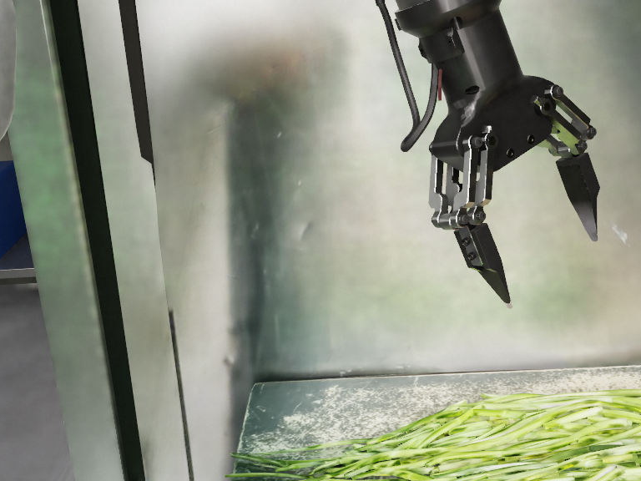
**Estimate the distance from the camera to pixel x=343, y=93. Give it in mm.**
847 millimetres.

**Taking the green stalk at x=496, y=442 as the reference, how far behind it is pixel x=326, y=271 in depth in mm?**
135 millimetres.

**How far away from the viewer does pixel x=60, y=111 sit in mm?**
860 millimetres.

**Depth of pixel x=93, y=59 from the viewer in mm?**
842 millimetres.

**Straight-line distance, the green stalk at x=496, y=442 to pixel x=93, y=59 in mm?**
527 millimetres.

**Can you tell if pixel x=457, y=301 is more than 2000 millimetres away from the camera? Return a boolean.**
False

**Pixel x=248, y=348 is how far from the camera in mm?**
949 millimetres.

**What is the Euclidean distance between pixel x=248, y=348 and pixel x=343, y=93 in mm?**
300 millimetres.

